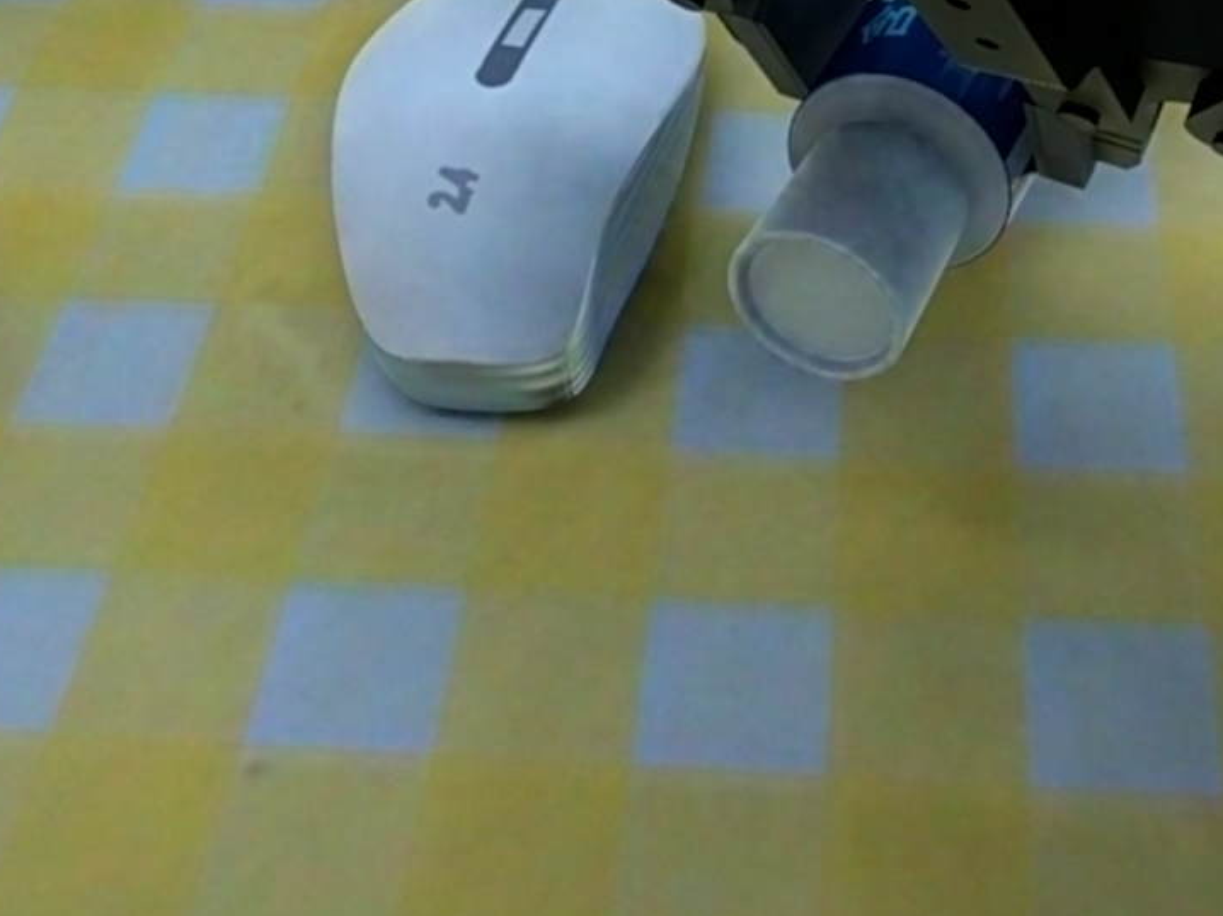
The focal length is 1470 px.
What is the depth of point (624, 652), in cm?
21.7
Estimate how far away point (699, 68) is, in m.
0.266
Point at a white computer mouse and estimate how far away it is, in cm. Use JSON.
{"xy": [460, 142], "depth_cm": 23.4}
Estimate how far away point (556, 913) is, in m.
0.194
